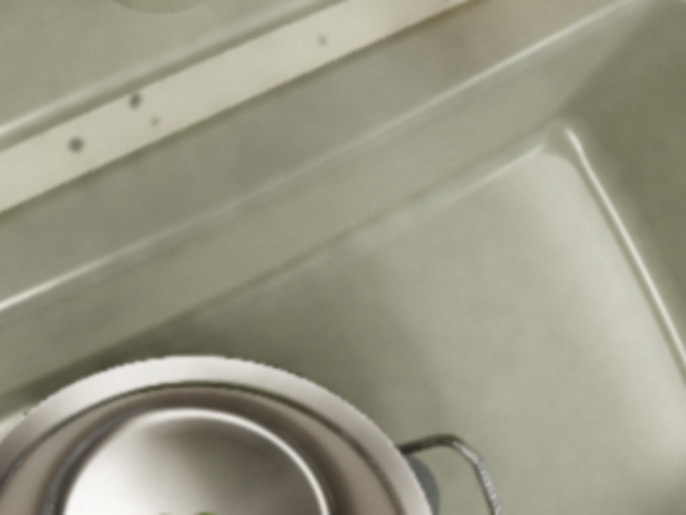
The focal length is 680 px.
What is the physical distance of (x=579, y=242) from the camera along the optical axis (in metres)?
0.20

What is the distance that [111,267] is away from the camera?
10.6cm

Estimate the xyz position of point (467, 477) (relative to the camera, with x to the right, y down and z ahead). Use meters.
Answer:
(0.036, 0.062, 0.185)

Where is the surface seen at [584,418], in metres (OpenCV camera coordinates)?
(0.074, 0.050, 0.195)

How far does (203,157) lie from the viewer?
0.11 metres

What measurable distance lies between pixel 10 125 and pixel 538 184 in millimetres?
154

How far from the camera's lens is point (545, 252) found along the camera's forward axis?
0.20 meters

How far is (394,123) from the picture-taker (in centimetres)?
12.0

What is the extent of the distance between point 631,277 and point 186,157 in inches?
6.08

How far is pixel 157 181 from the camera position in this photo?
10.9 centimetres

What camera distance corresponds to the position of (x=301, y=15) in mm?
122

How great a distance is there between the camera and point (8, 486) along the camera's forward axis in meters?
0.12

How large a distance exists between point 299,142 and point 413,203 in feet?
0.27

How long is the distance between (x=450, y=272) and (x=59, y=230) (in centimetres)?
11.8

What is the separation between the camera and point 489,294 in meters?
0.20

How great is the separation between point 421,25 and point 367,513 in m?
0.11

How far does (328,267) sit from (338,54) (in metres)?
0.07

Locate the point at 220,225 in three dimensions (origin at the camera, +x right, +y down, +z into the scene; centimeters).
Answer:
(-2.1, -0.5, 11.4)
